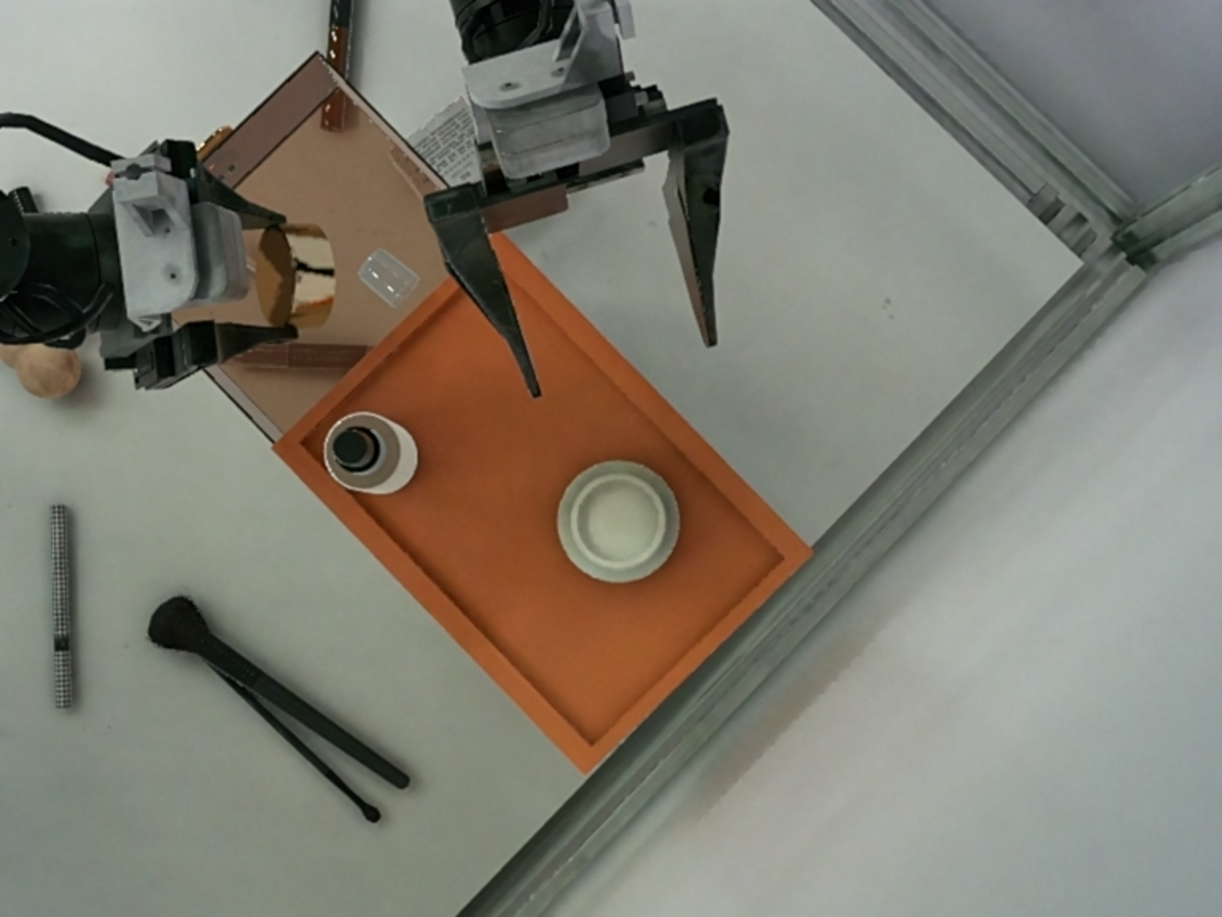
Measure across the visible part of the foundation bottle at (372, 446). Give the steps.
Actual size ≈ 3.7 cm
Edge pixels: (358, 490), (382, 417)
Apparent size = √((382 - 358)² + (490 - 417)²) = 77 px
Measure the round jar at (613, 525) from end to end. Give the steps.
Actual size ≈ 6.0 cm
Edge pixels: (576, 564), (661, 478)
Apparent size = √((661 - 576)² + (564 - 478)²) = 121 px
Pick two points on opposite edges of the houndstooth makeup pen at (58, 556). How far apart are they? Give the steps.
Actual size ≈ 8.4 cm
Edge pixels: (57, 504), (61, 636)
Apparent size = √((61 - 57)² + (636 - 504)²) = 132 px
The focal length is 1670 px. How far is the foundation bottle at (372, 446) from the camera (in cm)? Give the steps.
Distance = focal length · actual size / apparent size = 1670 · 3.7 / 77 = 80.2 cm
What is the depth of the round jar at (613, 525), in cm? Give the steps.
Distance = focal length · actual size / apparent size = 1670 · 6.0 / 121 = 82.8 cm
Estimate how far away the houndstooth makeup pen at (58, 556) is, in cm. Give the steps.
Distance = focal length · actual size / apparent size = 1670 · 8.4 / 132 = 106.3 cm
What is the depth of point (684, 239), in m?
0.740
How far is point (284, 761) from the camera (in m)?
1.069
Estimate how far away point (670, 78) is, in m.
1.087
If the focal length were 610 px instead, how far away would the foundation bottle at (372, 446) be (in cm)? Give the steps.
Distance = focal length · actual size / apparent size = 610 · 3.7 / 77 = 29.3 cm
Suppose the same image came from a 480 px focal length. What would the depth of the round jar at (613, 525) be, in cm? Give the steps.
Distance = focal length · actual size / apparent size = 480 · 6.0 / 121 = 23.8 cm
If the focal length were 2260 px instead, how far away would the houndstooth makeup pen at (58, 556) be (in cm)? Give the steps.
Distance = focal length · actual size / apparent size = 2260 · 8.4 / 132 = 143.8 cm
